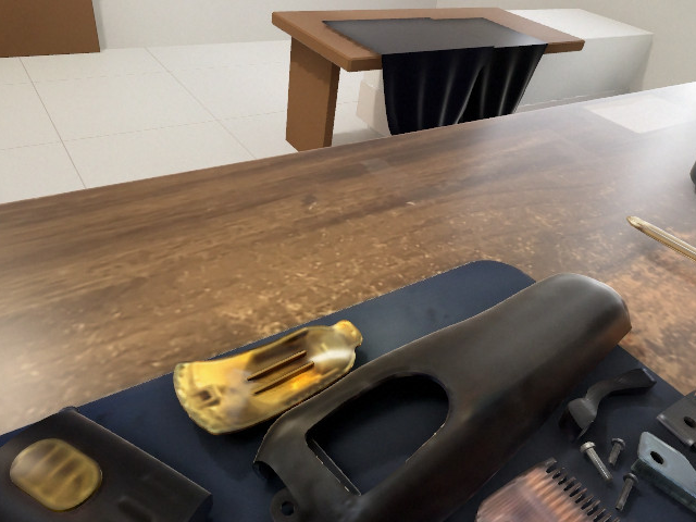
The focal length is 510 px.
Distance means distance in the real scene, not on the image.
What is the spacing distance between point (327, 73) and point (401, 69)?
0.260 meters

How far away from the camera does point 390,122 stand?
158.7 centimetres

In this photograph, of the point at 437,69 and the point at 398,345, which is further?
the point at 437,69

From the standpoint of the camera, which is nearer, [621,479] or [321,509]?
[321,509]

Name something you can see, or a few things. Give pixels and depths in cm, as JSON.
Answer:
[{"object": "grey cutter blade", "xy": [693, 408], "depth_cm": 16.8}, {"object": "silver toothed blade", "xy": [518, 498], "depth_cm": 13.5}, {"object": "black lever", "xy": [569, 423], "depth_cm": 15.3}, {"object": "blue bracket plate", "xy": [671, 472], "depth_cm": 14.2}]

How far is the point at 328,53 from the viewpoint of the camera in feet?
4.855

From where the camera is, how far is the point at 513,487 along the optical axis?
0.138 meters

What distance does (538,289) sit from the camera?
0.186 meters

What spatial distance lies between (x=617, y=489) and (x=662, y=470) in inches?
0.52

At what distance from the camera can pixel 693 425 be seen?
0.164 meters

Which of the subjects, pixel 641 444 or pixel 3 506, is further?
pixel 641 444

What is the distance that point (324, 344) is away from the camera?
0.546 ft

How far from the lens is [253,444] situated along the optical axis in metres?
0.141

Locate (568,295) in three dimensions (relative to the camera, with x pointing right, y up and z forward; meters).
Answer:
(0.078, -0.012, 0.182)

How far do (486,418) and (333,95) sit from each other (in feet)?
5.384

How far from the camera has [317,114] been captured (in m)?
1.747

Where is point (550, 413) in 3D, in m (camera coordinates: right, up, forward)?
(0.064, -0.048, 0.160)

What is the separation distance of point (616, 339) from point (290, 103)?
182.7 centimetres
